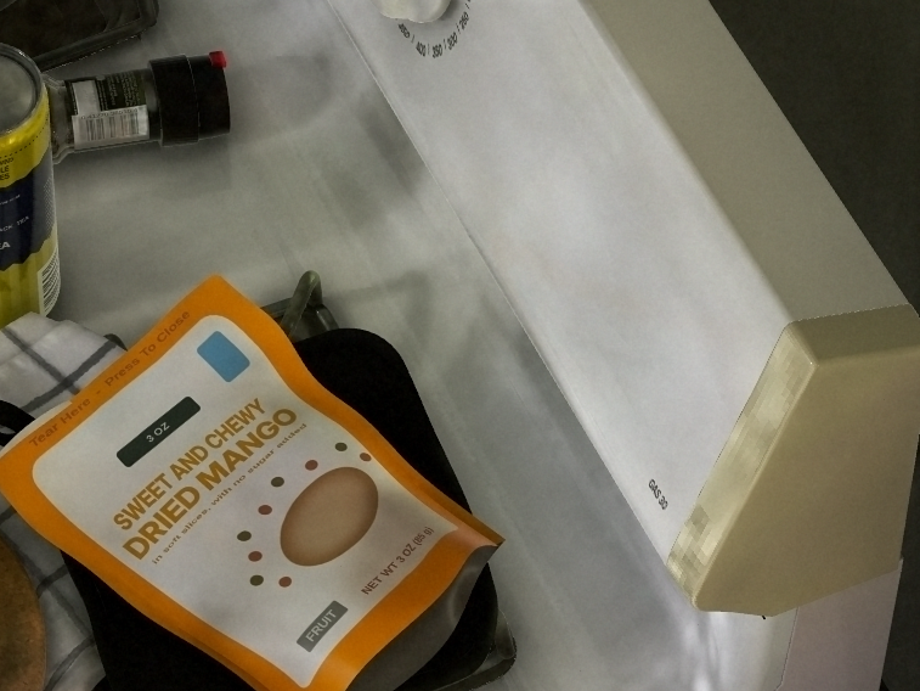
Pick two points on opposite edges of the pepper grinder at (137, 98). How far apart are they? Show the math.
Actual size ≈ 3.4 cm
Opposite edges: (133, 69), (143, 142)
Apparent size = sqrt((143 - 133)^2 + (142 - 69)^2) = 74 px
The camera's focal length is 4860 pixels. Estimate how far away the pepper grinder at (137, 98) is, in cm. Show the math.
Distance from the camera = focal length * actual size / apparent size = 4860 * 3.4 / 74 = 223.3 cm
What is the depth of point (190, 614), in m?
2.031
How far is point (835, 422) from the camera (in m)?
1.890
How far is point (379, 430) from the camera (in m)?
2.100
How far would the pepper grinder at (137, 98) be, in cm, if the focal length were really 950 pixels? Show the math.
Distance from the camera = focal length * actual size / apparent size = 950 * 3.4 / 74 = 43.6 cm
